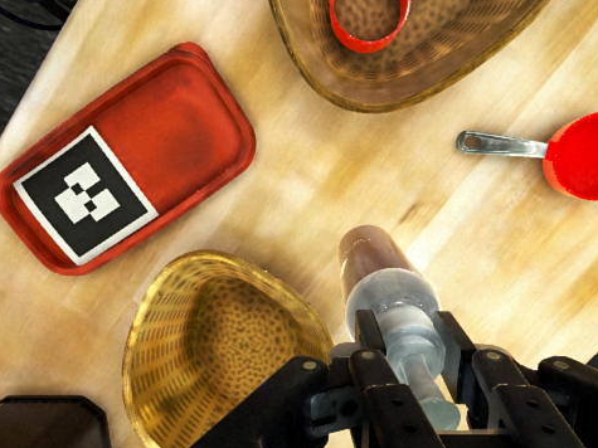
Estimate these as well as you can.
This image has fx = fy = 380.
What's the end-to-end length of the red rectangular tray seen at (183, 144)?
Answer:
9.6 inches.
